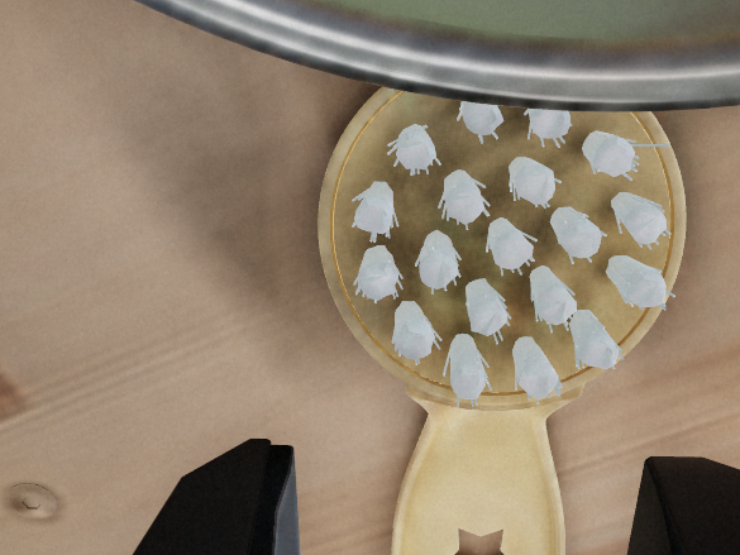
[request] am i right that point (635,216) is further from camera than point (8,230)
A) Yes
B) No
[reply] B)
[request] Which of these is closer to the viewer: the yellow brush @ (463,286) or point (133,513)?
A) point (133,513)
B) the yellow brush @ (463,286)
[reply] B)
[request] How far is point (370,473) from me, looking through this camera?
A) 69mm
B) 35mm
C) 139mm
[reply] C)
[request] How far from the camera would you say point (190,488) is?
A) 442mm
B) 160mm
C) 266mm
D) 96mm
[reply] D)
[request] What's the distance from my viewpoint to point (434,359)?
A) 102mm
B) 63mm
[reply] A)
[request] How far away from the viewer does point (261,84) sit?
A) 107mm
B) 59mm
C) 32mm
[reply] A)
